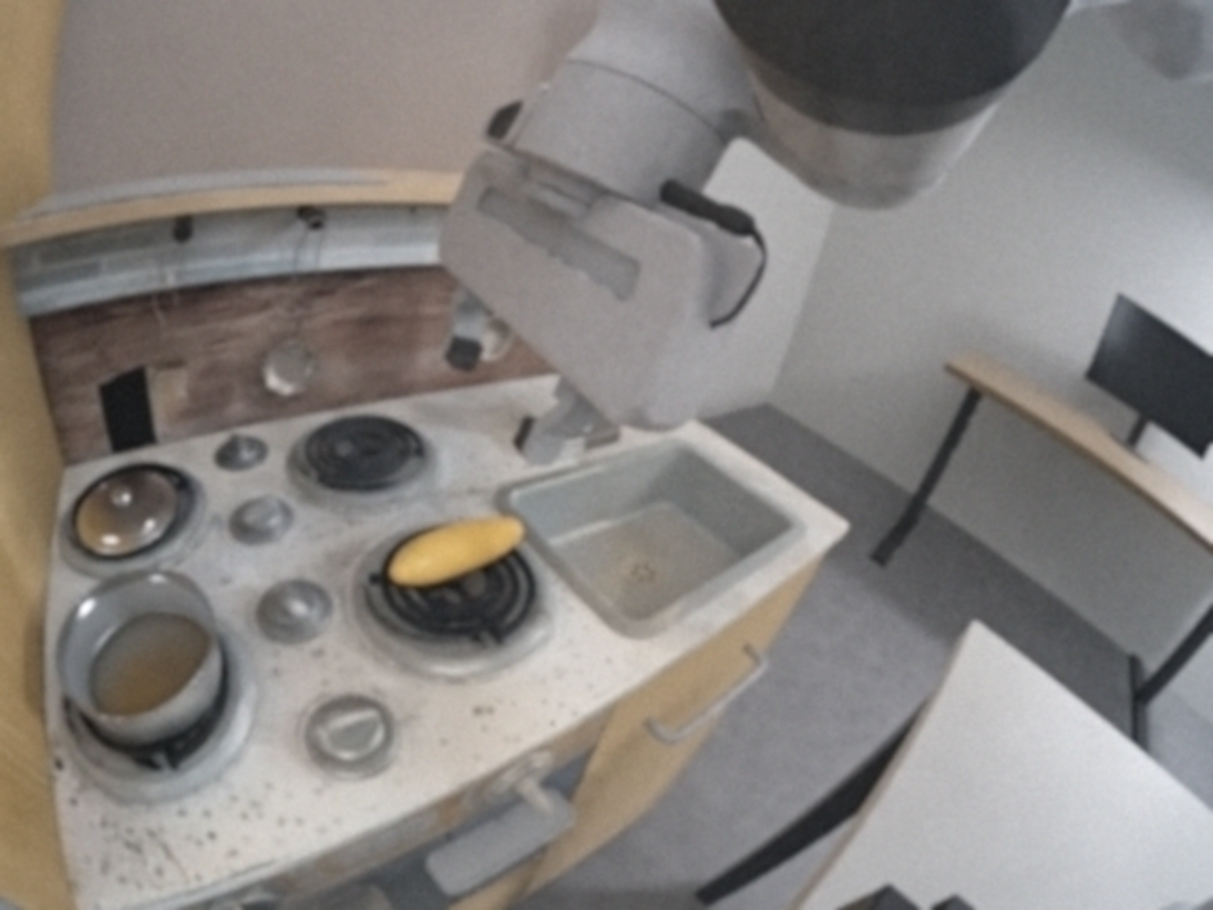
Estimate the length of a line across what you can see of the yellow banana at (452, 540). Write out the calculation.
Real size ≈ 2.8 cm
Opposite edges: (447, 525), (462, 570)
Size in the image = √((462 − 447)² + (570 − 525)²) = 47 px
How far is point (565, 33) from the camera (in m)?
0.511
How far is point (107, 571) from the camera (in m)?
0.237
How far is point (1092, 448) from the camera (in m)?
1.085
